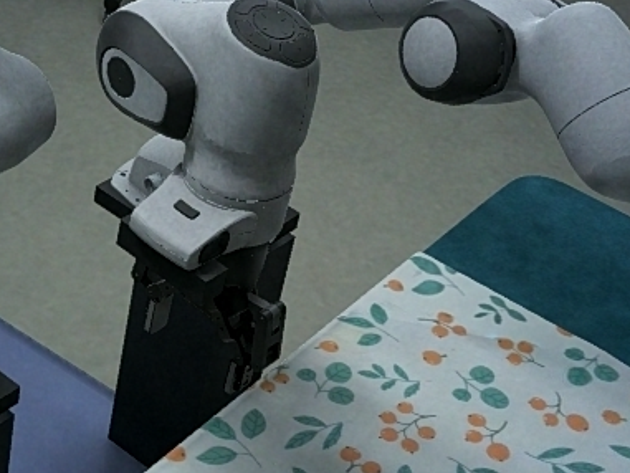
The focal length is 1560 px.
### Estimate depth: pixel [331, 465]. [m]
Roughly 1.70 m

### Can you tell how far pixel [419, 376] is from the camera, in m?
Roughly 1.84 m

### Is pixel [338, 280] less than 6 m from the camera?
Yes

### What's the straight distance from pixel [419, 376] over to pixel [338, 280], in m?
Roughly 1.32 m

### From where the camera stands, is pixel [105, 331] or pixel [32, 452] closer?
Pixel [32, 452]

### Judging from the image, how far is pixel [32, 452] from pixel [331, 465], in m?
Roughly 0.61 m

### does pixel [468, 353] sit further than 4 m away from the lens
No

